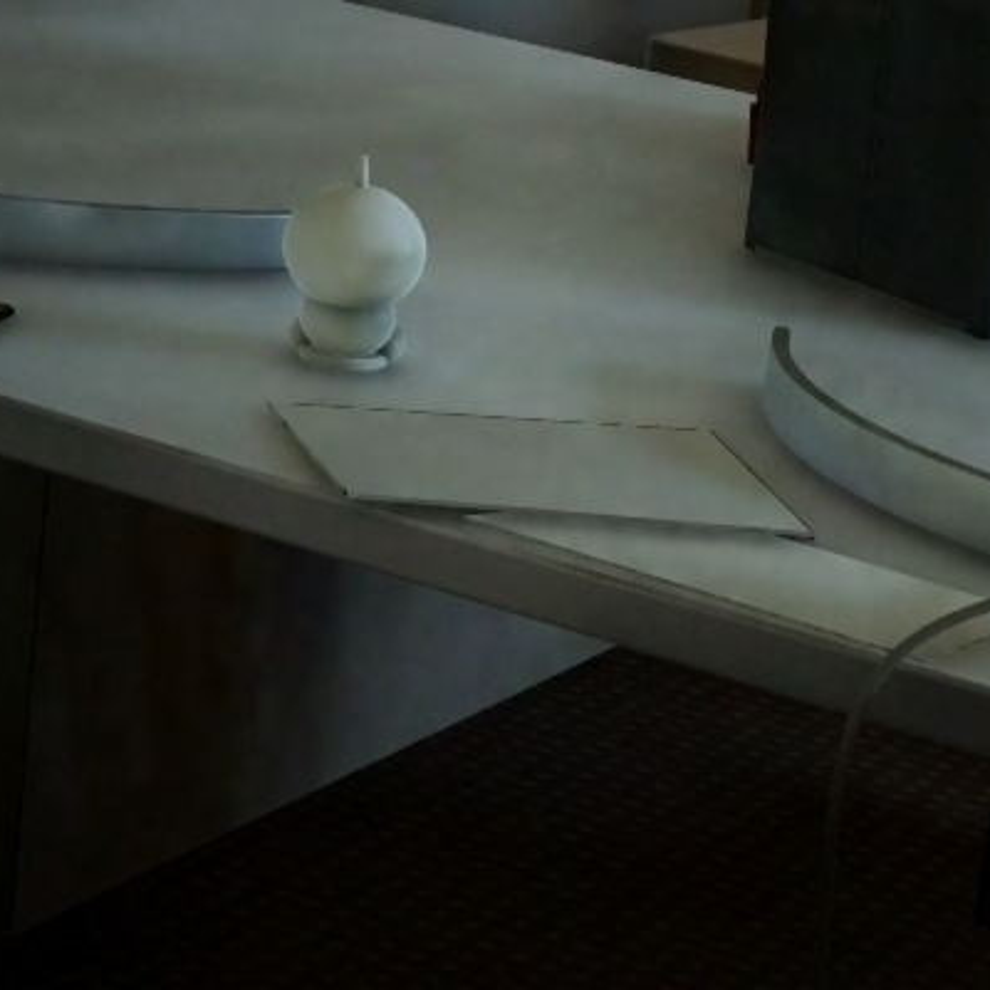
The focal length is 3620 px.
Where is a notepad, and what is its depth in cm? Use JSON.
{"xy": [384, 446], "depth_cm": 111.6}
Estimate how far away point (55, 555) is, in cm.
253.5
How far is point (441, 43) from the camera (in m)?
1.826
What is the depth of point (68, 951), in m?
2.608
